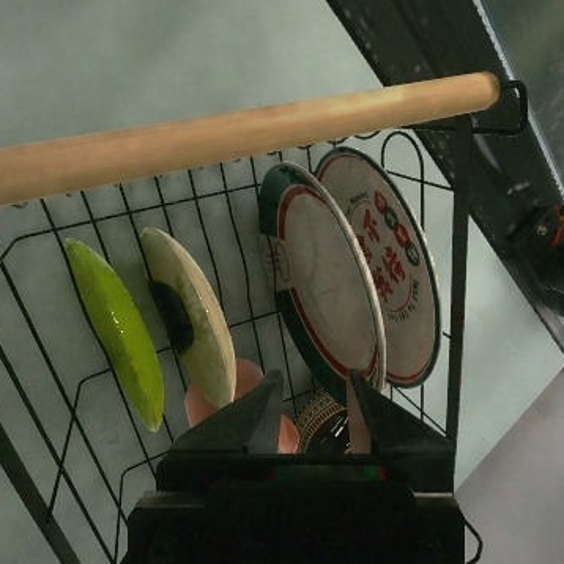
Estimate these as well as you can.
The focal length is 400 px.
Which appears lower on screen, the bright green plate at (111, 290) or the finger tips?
the finger tips
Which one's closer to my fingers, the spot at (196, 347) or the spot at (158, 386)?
the spot at (158, 386)
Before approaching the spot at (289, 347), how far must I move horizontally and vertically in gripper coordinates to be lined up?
31 mm left, 42 mm down
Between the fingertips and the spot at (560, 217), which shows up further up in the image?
the spot at (560, 217)
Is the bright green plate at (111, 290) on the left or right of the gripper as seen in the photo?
left
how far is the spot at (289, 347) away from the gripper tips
around 273 mm
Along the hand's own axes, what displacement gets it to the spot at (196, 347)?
107 mm left, 18 mm down, 170 mm forward
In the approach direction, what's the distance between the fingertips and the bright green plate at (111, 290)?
around 50 mm
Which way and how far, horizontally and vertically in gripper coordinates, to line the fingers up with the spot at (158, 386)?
100 mm left, 17 mm down
